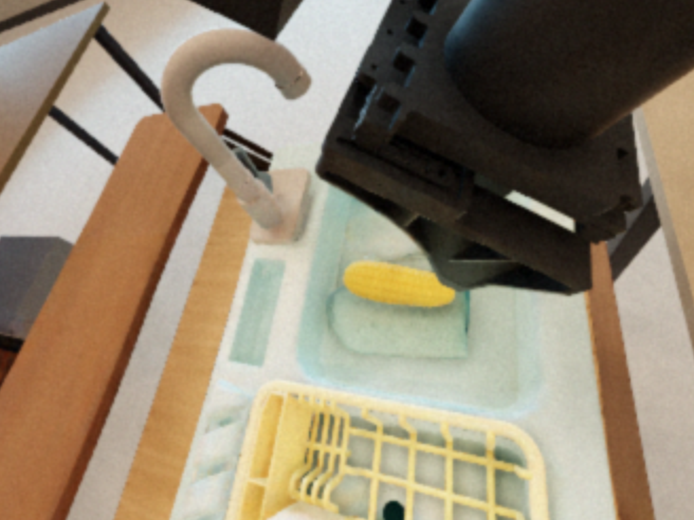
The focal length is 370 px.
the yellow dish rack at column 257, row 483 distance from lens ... 25.8 cm
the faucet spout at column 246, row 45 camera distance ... 18.5 cm
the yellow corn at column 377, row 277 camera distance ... 31.8 cm
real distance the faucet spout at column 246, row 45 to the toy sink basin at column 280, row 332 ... 21.0 cm
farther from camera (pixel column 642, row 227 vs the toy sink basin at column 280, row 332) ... pixel column 642, row 227
